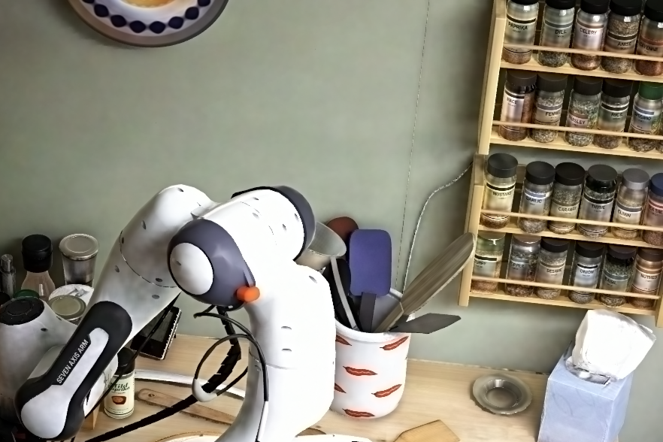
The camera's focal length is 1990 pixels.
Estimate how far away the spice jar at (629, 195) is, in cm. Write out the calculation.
Real size ≈ 4.4 cm
Endpoints: (617, 193), (646, 199)
Size in the image = sqrt((646 - 617)^2 + (199 - 193)^2) = 30 px
Distance from the camera = focal length * real size / size in the image = 1990 * 4.4 / 30 = 291.9 cm
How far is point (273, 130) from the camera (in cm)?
307.7
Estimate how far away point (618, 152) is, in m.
2.956
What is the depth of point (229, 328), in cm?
270.7
